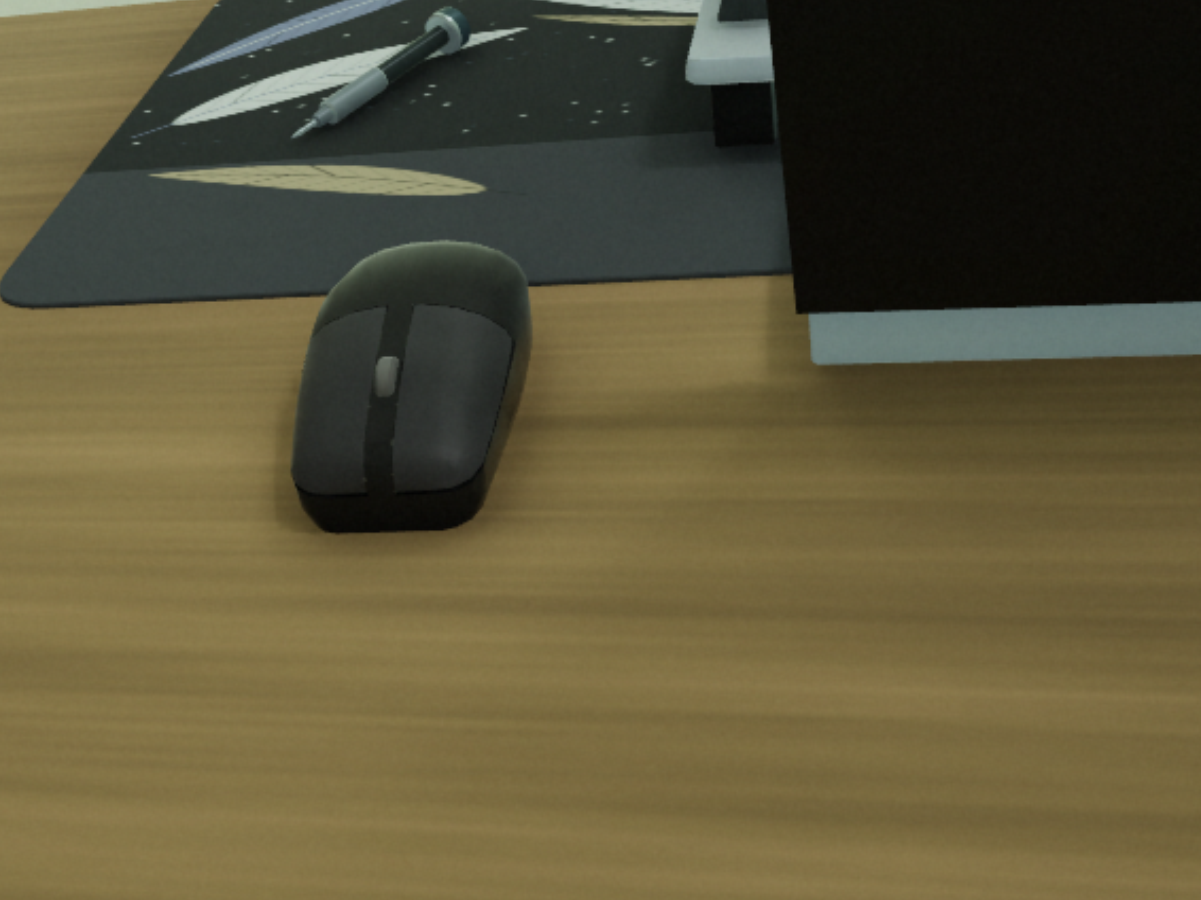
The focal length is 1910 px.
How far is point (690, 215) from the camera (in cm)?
61.4
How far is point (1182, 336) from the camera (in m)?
0.493
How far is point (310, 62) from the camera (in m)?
0.786
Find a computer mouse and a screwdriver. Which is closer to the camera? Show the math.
Computer mouse: at (393, 457), depth ≈ 49.0 cm
Screwdriver: at (450, 35), depth ≈ 75.7 cm
Comparison: 49.0 < 75.7
Closer to the camera: computer mouse
